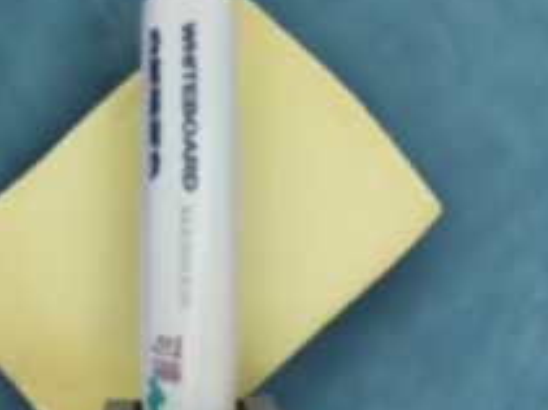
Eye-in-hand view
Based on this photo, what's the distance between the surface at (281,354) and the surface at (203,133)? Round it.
5cm
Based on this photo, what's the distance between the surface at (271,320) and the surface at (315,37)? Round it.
7cm
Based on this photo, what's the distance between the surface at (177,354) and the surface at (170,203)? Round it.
2cm
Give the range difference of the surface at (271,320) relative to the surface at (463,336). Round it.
-3cm
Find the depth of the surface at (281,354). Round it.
10cm
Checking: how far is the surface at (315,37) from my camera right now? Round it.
12cm
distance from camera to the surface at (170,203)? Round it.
7cm
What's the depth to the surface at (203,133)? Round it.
7cm
